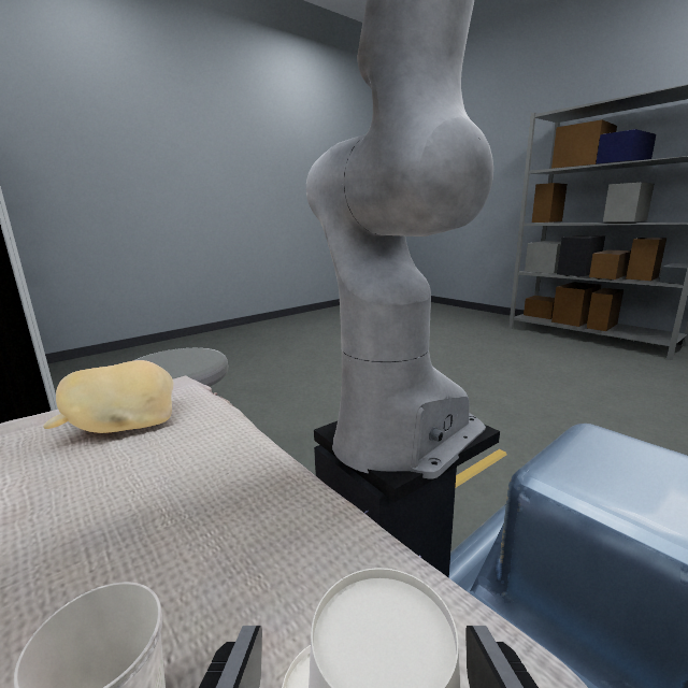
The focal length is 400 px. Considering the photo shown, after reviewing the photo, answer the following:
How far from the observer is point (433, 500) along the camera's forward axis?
20.92 inches

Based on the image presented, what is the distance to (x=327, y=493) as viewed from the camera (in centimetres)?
47.1

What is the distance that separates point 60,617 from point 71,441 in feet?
1.418

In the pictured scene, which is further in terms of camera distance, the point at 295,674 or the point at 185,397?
the point at 185,397

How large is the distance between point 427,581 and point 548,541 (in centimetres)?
16.3

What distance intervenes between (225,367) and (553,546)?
108.7 centimetres

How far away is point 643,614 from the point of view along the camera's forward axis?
37.1cm

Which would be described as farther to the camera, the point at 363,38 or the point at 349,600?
the point at 363,38

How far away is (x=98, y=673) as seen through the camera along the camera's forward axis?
0.853ft

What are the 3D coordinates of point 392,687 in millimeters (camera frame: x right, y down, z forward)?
(16, 113, 132)

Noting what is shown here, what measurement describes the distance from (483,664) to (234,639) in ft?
0.828

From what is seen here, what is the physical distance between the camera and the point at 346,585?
168mm

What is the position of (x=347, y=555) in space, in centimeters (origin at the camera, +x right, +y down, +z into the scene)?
(0.4, 20.3, 38.5)

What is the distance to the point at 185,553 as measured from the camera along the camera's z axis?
392 mm

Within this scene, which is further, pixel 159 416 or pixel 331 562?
pixel 159 416

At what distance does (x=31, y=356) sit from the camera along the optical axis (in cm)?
132.8

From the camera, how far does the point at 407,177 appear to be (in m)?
0.349
